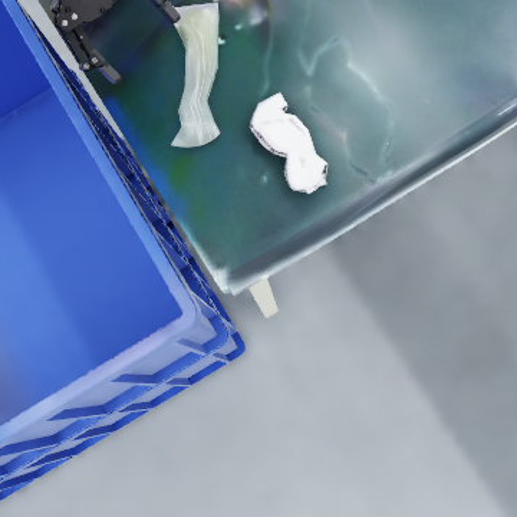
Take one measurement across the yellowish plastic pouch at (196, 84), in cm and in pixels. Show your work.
Physical span ≈ 16.3 cm
Endpoints: (195, 146), (198, 4)
Span in pixels = √((198 - 195)² + (146 - 4)²) = 142 px
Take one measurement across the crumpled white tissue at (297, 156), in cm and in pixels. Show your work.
Physical span ≈ 11.3 cm
Endpoints: (260, 101), (318, 187)
Span in pixels = √((318 - 260)² + (187 - 101)²) = 104 px
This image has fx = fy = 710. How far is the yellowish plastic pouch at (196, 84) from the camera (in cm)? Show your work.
Depth = focal length · physical span / span in pixels = 710 · 16.3 / 142 = 81.5 cm
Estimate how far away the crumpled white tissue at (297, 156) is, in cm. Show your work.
Depth = focal length · physical span / span in pixels = 710 · 11.3 / 104 = 77.1 cm
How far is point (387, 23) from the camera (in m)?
0.764
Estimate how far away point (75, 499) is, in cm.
146.0
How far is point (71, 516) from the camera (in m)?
1.454
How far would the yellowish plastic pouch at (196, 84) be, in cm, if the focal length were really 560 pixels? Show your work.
Depth = focal length · physical span / span in pixels = 560 · 16.3 / 142 = 64.3 cm
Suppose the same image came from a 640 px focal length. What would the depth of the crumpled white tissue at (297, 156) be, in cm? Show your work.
Depth = focal length · physical span / span in pixels = 640 · 11.3 / 104 = 69.5 cm
